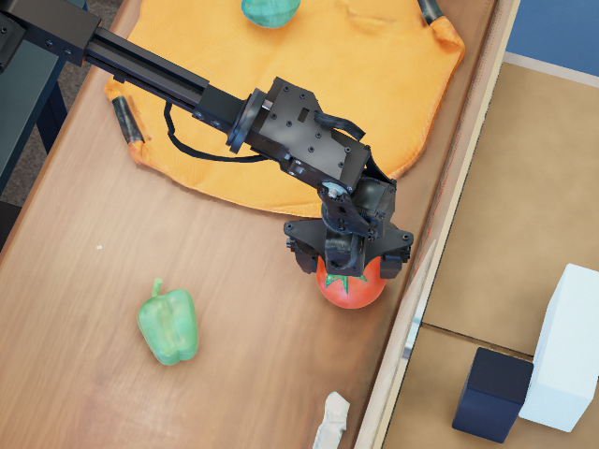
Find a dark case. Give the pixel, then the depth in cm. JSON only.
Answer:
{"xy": [504, 398], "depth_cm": 87.9}

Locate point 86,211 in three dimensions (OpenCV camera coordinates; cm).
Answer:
(-18.7, -1.1, 115.0)

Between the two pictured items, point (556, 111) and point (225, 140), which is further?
point (225, 140)

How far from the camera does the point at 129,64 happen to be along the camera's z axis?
0.902 metres

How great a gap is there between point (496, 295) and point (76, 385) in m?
0.352

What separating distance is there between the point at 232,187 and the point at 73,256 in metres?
0.151

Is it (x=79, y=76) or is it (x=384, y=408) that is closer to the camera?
(x=384, y=408)

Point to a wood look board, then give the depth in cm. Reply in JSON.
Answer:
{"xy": [413, 295], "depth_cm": 99.6}

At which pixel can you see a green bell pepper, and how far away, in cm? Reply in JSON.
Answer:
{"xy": [161, 312], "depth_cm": 106.5}

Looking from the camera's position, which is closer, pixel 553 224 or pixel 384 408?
pixel 384 408

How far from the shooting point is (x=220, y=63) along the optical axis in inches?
47.75

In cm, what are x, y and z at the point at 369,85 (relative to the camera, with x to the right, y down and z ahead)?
(6.4, -12.8, 120.3)

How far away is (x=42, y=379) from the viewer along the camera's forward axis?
3.559 feet

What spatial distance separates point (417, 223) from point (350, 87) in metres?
0.148

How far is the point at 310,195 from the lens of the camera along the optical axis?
3.783 feet

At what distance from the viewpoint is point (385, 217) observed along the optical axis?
94.4 cm

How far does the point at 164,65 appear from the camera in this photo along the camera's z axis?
908mm

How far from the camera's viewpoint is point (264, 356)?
43.07 inches

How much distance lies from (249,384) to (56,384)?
15.9cm

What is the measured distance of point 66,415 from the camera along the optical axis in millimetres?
1072
